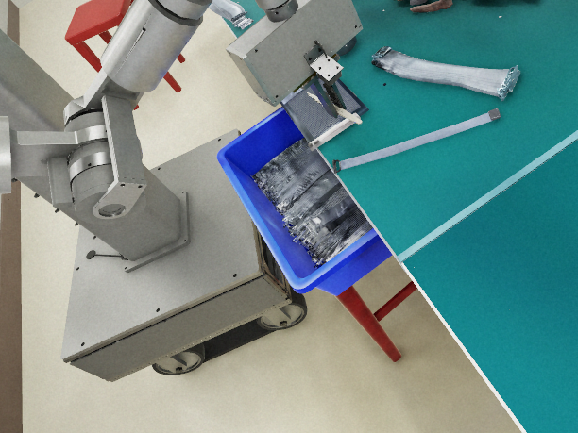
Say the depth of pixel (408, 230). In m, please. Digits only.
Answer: 0.65
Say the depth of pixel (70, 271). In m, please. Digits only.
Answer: 2.19
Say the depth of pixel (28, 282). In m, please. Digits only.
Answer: 2.27
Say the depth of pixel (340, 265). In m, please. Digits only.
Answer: 0.84
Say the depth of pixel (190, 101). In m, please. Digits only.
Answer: 2.52
